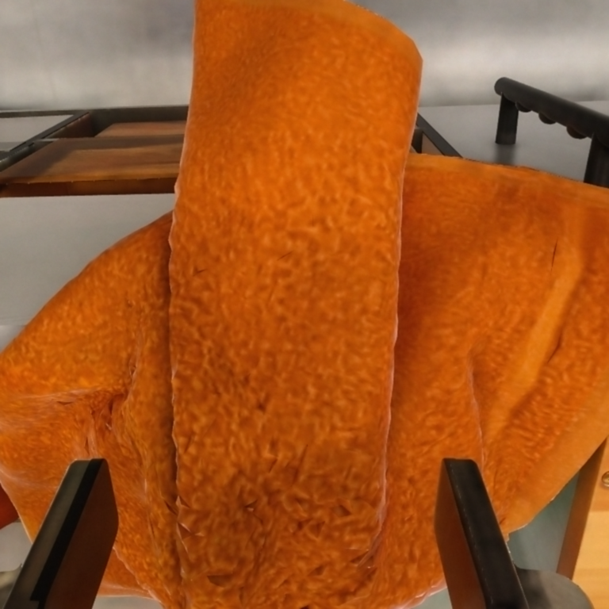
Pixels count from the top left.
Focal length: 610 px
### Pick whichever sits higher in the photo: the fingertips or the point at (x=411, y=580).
the fingertips

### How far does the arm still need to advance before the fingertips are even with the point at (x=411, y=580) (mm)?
about 11 millimetres

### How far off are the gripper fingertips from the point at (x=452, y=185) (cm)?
about 10.7 centimetres

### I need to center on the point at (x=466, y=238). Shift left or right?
right

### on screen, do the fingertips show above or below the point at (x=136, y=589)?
above

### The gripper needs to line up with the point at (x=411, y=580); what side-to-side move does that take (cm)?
right by 3.8 centimetres

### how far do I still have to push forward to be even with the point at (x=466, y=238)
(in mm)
about 69 millimetres

